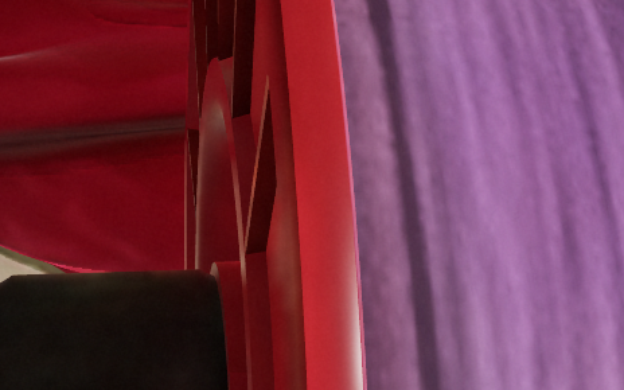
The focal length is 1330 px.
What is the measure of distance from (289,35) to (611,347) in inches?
1.69

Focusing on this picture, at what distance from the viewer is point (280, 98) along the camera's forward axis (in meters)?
0.117

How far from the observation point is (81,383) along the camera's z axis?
7.06 inches

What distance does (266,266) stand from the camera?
15.2cm

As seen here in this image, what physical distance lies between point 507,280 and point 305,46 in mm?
30

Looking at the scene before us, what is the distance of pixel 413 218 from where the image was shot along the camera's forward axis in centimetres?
12.8

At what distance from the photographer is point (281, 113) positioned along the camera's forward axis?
0.116 metres

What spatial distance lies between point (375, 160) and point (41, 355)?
0.231ft

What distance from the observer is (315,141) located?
11.3 centimetres

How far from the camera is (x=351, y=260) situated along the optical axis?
0.360 feet

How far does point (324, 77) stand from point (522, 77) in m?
0.032

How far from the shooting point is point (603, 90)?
14.1 centimetres

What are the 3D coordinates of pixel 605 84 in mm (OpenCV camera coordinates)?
(31, -12, 141)

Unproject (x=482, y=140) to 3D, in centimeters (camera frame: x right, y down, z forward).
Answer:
(1.7, -0.5, 13.4)

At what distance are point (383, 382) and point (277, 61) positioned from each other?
1.21 inches

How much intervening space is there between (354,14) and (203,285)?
0.064 m

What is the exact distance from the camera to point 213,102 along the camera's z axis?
0.203 m

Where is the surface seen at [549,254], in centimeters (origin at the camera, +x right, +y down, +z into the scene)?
(2.3, 0.6, 12.9)
